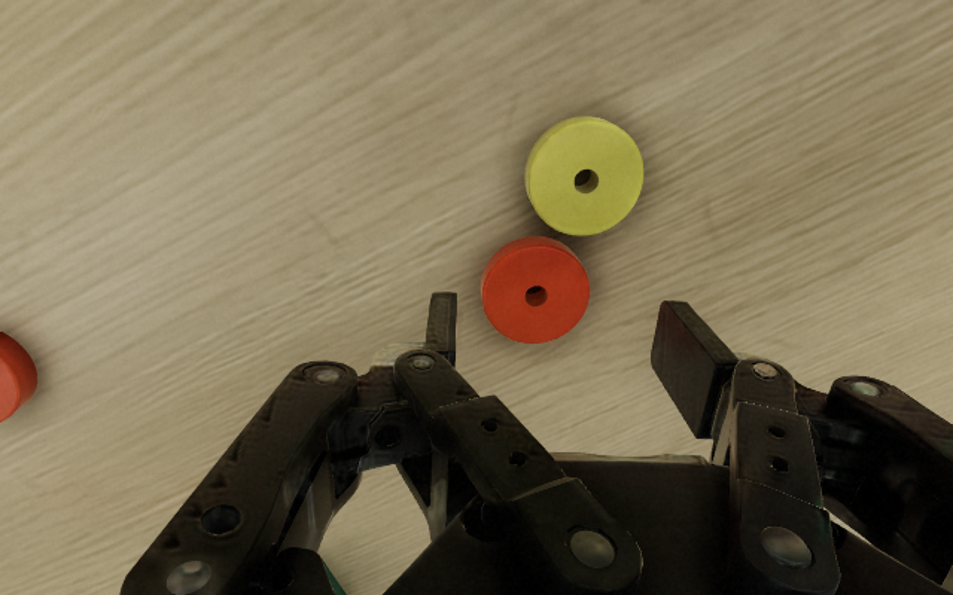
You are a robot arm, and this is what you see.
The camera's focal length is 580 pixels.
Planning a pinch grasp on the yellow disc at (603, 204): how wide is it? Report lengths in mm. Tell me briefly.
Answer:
Roughly 36 millimetres.
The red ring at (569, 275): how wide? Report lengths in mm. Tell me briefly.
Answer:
Around 36 millimetres across.
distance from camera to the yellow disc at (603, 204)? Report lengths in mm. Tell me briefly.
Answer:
The depth is 180 millimetres.
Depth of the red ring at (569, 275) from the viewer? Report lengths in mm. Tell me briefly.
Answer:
Maybe 189 millimetres.
